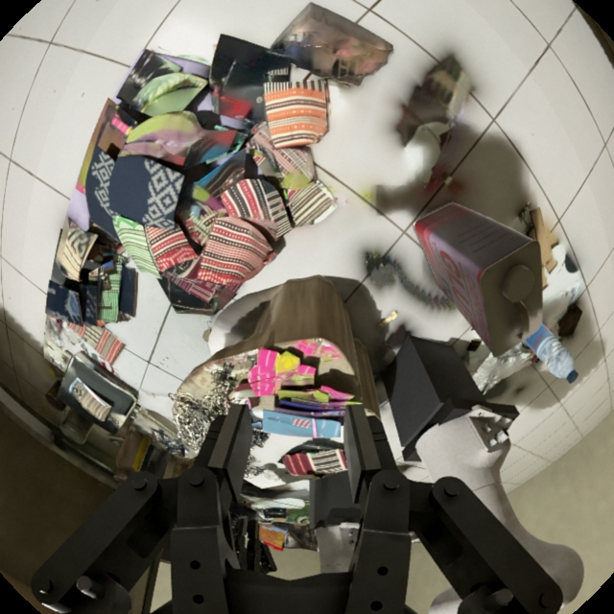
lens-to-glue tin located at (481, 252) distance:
0.298 meters
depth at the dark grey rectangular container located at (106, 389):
0.639 meters
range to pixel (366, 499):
0.072 meters
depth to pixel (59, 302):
0.434 meters
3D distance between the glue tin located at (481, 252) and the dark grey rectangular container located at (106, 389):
0.915 meters
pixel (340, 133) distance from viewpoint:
0.400 meters
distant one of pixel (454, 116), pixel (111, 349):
Pixel (111, 349)
